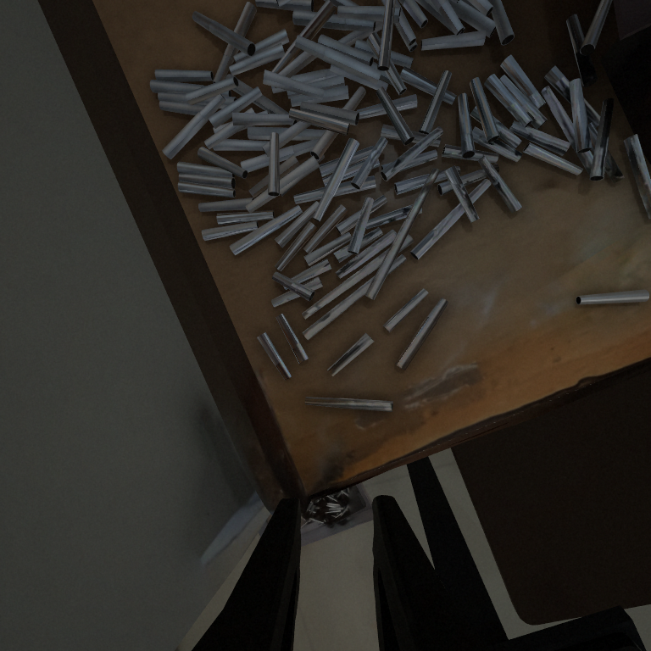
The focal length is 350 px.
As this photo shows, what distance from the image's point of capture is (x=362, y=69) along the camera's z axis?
23.9 cm

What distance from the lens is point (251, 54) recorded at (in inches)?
9.94

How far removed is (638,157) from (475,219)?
11.1 cm

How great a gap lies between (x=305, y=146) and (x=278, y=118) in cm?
2.6

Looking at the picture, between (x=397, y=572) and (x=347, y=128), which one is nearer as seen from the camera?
(x=397, y=572)

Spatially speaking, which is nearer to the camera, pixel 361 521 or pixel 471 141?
pixel 471 141

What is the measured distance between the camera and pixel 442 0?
0.235 m

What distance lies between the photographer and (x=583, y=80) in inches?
9.39

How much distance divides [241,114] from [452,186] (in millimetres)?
154

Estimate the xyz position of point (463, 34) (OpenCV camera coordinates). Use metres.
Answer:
(0.095, -0.200, 0.243)

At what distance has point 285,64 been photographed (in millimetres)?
255

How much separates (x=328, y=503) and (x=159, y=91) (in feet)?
2.990

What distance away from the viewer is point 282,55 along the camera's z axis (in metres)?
0.258

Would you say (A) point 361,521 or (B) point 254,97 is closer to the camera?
(B) point 254,97

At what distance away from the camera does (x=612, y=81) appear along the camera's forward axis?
239mm

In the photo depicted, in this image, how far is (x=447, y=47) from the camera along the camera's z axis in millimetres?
248

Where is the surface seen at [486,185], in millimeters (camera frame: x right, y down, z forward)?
(113, -98, 247)
